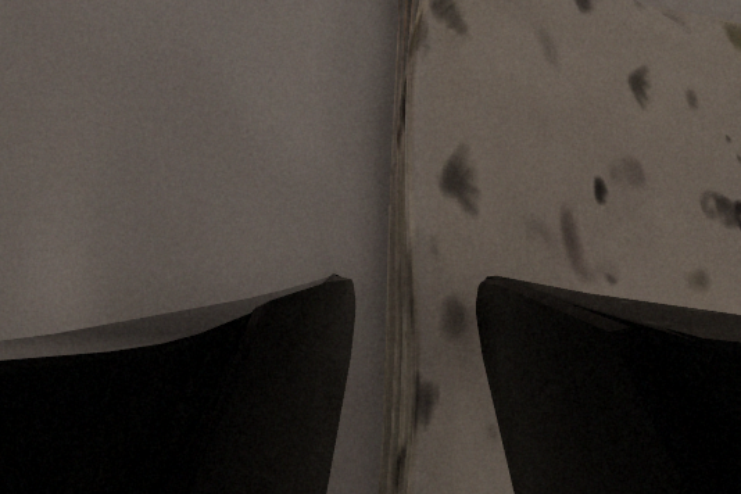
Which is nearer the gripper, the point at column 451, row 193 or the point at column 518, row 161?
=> closer: the point at column 451, row 193
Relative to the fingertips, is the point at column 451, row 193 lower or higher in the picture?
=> higher
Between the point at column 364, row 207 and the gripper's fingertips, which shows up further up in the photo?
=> the point at column 364, row 207
